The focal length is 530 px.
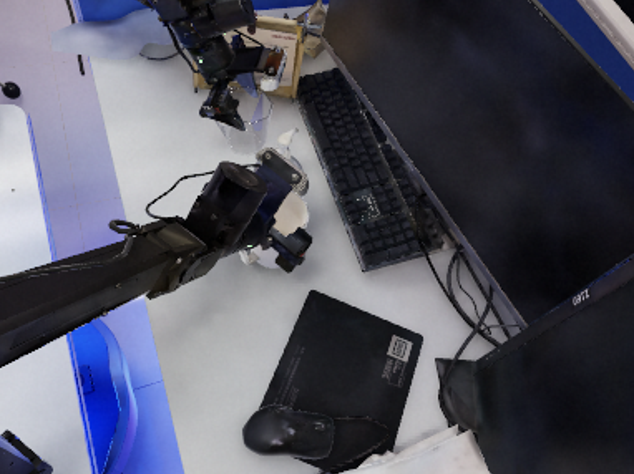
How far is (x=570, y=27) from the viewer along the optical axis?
67.8cm

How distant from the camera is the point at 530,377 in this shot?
0.673 meters

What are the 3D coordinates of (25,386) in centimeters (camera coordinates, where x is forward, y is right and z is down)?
(76.3, -38.5, 19.9)

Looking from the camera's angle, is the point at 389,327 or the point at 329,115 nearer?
the point at 389,327

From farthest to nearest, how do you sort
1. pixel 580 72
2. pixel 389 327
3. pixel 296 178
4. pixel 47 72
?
pixel 47 72 > pixel 389 327 > pixel 296 178 > pixel 580 72

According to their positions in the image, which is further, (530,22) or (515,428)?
(515,428)

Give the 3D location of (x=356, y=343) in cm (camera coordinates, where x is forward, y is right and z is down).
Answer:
(85.0, 6.5, 16.8)

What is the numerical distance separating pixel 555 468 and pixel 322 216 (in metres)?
0.532

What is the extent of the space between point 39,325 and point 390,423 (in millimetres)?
544

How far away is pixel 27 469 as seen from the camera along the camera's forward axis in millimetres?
567

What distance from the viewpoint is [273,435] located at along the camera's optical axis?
736 mm

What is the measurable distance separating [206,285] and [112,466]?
635 mm

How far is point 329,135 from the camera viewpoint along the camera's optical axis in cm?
99.9

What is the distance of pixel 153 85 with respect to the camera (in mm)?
1032

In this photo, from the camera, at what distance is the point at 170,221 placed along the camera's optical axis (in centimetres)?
56.8

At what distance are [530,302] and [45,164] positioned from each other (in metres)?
1.572

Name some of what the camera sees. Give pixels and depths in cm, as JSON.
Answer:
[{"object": "black mouse", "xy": [286, 435], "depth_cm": 73.6}, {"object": "black computer monitor", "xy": [588, 153], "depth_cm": 54.7}]

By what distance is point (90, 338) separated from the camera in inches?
52.97
